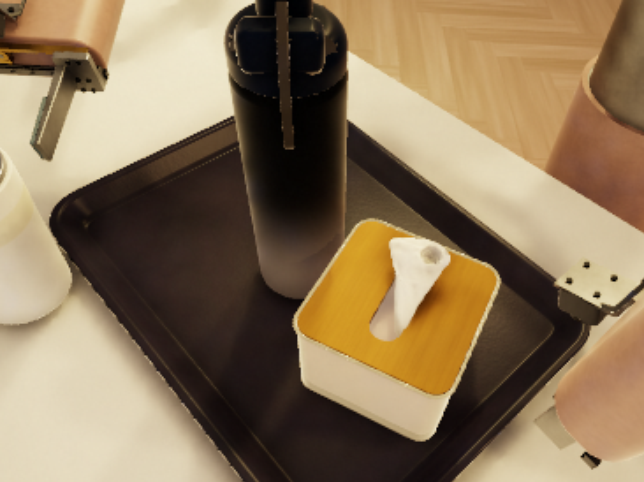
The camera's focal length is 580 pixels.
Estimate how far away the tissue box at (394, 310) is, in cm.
43.0
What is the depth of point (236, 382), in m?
0.451
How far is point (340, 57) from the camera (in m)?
0.334
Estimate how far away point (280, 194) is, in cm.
39.4
